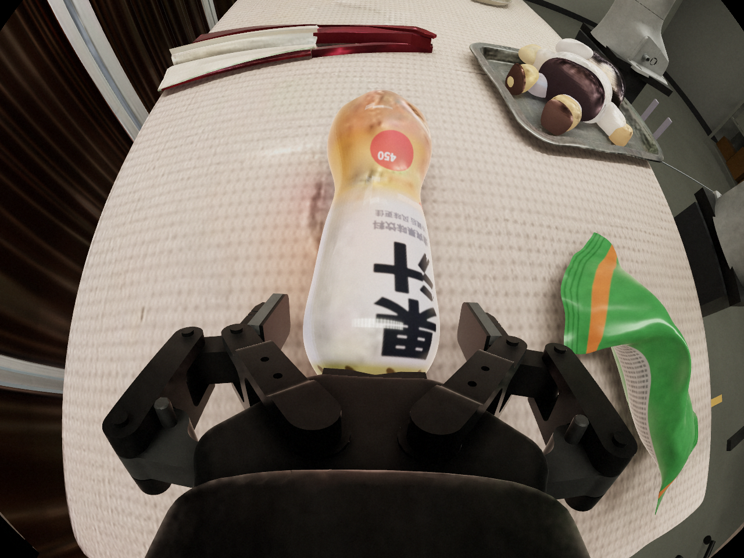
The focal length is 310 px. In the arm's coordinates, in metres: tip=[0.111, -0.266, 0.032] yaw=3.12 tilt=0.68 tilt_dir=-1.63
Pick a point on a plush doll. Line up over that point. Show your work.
Plush doll: pixel (583, 86)
Where the gripper would land: (372, 322)
Gap right in the image ≈ 0.201 m
Gap up in the image ≈ 0.225 m
Image right, in the arm's axes = (cos(yaw), sin(yaw)) = (cos(3.12), sin(3.12)) = (-1.000, 0.022)
Image up, in the arm's axes = (-sin(yaw), cos(yaw)) = (-0.022, -1.000)
Move = gap right × image right + gap up × image up = 0.201 × (-1.000, 0.022) + 0.225 × (-0.022, -1.000) = (-0.206, -0.221) m
New position = tip + move = (0.111, -0.266) + (-0.206, -0.221) = (-0.095, -0.487) m
Distance to move = √((-0.206)² + (-0.221)²) = 0.302 m
Lined up to begin with (within 0.02 m)? 0.302 ≥ 0.02, so no
